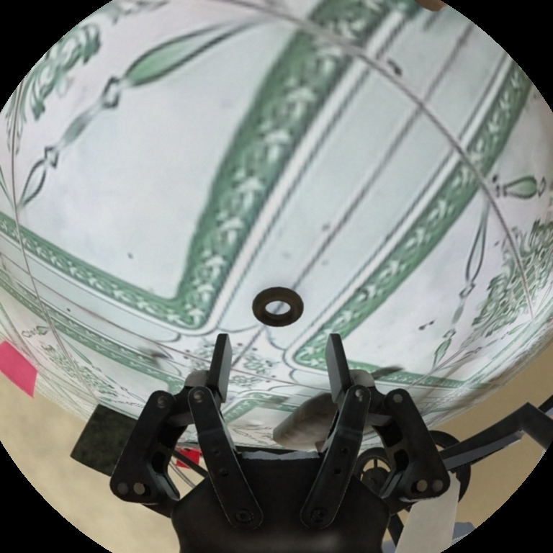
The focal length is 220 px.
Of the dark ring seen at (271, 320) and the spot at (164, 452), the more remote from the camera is the dark ring seen at (271, 320).
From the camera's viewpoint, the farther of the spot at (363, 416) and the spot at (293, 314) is the spot at (293, 314).
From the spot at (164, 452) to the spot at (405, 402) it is 115mm.
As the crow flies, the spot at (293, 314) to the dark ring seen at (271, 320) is 19mm.
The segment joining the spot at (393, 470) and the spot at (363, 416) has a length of 39mm.
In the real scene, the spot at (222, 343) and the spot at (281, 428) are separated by 315mm, point to point.
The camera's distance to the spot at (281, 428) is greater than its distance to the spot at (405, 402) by 250mm.
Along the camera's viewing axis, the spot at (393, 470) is 67mm out.
